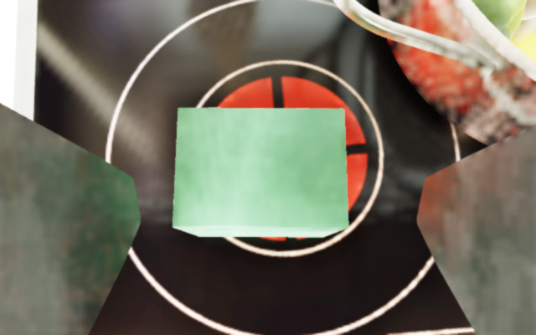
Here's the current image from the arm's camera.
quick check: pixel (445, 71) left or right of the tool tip Right!
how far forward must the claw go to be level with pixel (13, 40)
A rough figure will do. 3 in forward.
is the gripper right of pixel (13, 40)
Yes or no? yes
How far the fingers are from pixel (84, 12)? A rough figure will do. Around 4 in to pixel (84, 12).
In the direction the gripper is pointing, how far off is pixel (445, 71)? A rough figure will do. Approximately 1 in.
